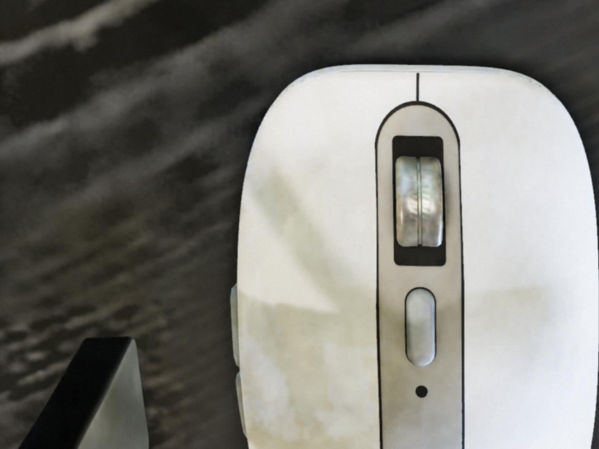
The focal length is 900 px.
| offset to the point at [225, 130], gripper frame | 3 cm to the left, 3 cm up and 2 cm forward |
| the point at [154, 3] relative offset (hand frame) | 4 cm to the left, 5 cm up and 2 cm forward |
